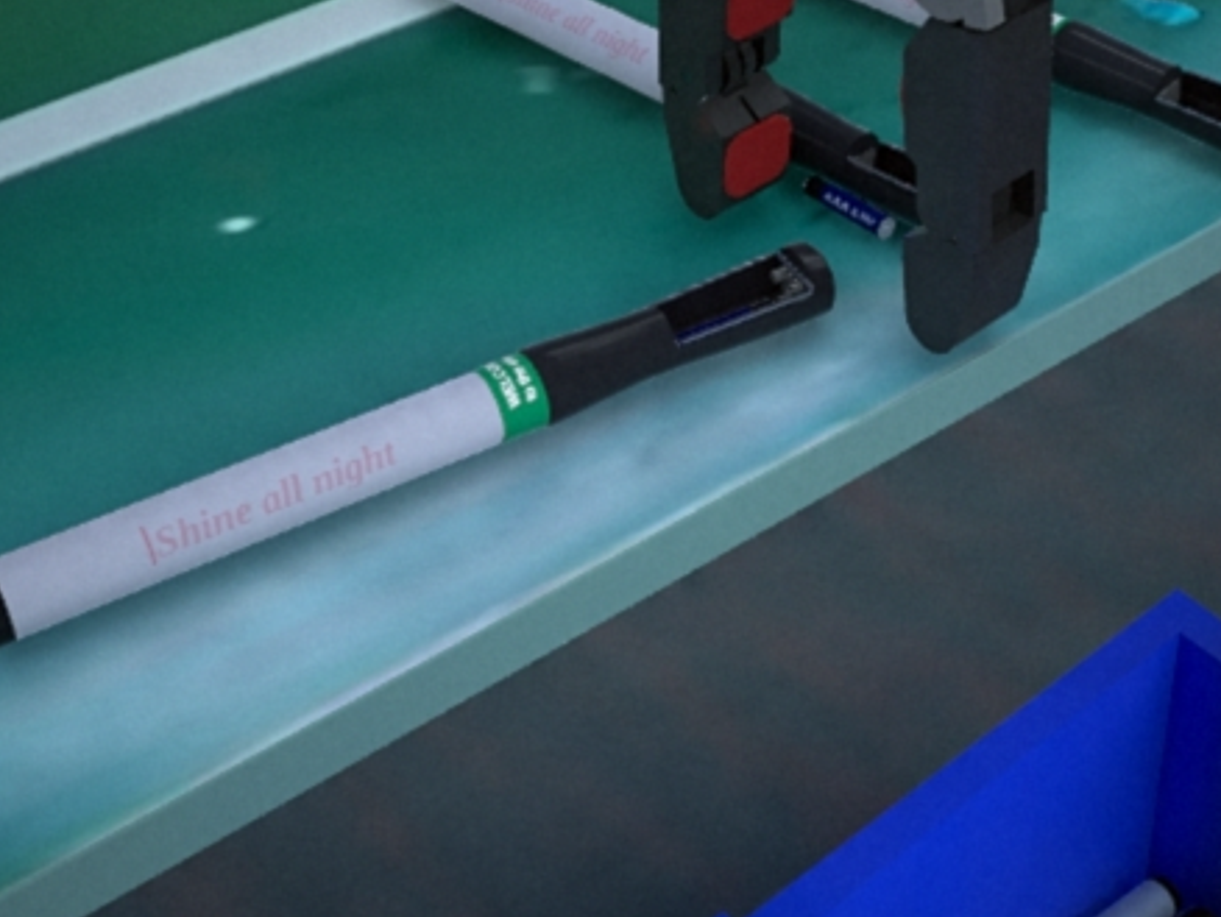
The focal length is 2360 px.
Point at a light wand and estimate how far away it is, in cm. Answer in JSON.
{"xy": [216, 525], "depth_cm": 78.7}
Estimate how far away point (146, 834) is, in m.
0.717
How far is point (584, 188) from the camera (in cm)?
98.3
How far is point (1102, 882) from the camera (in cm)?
149.2
